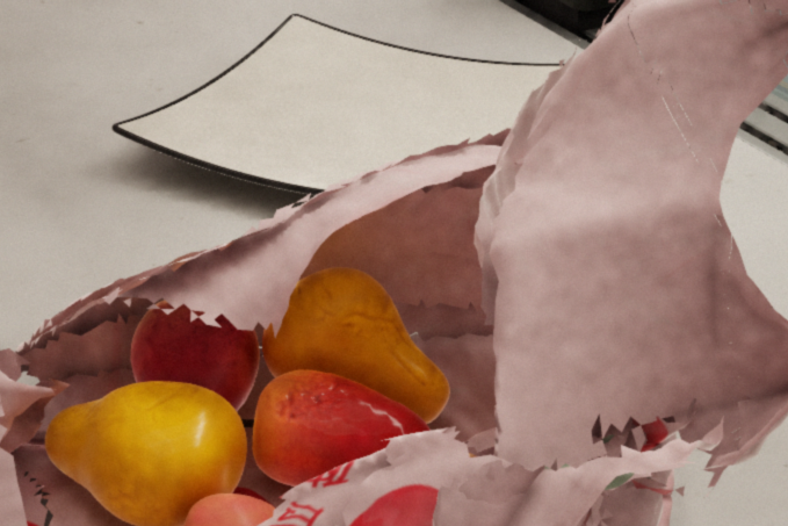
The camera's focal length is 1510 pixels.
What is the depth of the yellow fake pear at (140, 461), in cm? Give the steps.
True span: about 6.7 cm
Endpoints: (81, 484), (242, 423)
Apparent span = sqrt((242 - 81)^2 + (484 - 423)^2) = 172 px
Depth = focal length * true span / apparent span = 1510 * 6.7 / 172 = 58.8 cm
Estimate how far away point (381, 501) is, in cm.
48.2
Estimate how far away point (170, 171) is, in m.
0.887
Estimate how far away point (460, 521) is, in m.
0.437
